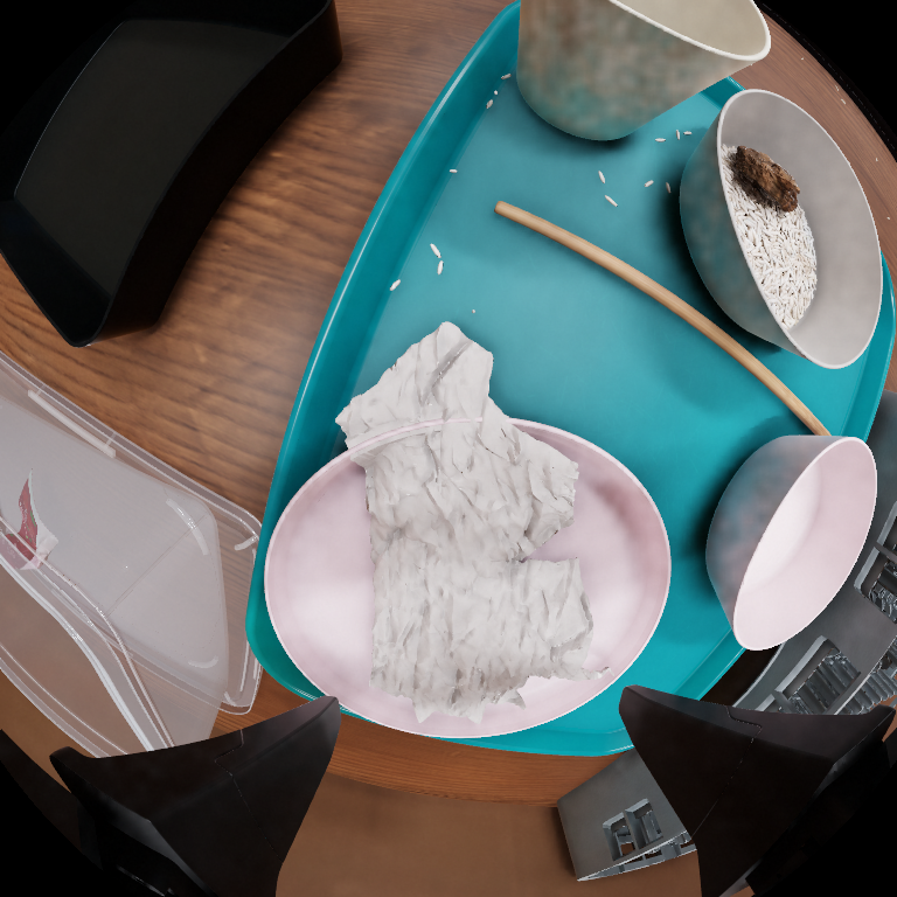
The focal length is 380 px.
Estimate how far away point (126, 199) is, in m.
0.115
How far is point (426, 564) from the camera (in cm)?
14.9
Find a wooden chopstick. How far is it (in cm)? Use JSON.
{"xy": [683, 313], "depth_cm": 12.8}
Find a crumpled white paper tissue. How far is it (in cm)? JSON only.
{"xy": [443, 544], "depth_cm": 14.7}
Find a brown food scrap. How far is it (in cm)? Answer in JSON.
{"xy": [756, 172], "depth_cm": 8.8}
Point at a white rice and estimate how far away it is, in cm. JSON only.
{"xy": [783, 228], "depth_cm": 10.5}
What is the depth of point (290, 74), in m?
0.085
